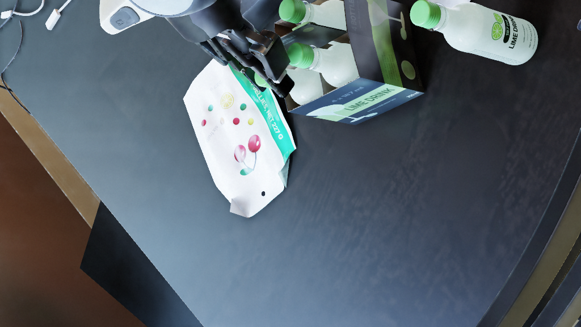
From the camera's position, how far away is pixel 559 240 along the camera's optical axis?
36.66 inches

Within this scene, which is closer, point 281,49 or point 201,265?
point 281,49

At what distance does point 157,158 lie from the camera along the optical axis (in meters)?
1.671

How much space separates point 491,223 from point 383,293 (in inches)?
6.56

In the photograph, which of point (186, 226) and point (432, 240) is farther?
point (186, 226)

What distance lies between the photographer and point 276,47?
1188mm

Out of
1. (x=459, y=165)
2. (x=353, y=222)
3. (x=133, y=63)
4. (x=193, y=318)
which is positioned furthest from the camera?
(x=193, y=318)

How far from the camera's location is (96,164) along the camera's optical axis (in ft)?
5.834

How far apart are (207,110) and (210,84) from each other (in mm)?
35

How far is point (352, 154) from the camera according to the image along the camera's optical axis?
1.398 m

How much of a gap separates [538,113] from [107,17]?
1.465 feet

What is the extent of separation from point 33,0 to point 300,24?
0.855 meters

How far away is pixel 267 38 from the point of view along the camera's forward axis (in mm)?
1182

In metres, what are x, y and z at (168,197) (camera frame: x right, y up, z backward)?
(-0.170, -0.047, -1.643)

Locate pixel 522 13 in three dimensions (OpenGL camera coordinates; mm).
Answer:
(243, 157, -1243)

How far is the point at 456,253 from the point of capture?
1270 mm

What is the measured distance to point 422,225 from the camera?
1.308 m
